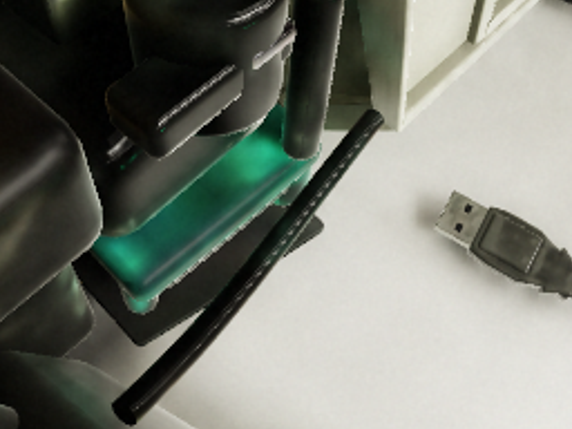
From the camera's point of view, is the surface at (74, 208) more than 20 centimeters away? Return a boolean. False
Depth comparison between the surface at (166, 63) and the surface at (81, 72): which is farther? The surface at (81, 72)
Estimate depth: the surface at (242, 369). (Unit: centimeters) 16.2 centimeters
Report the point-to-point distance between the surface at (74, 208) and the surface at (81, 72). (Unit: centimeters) 3.8 centimeters
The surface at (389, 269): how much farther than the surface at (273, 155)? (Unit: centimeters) 3.2 centimeters
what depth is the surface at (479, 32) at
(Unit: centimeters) 16.5 centimeters
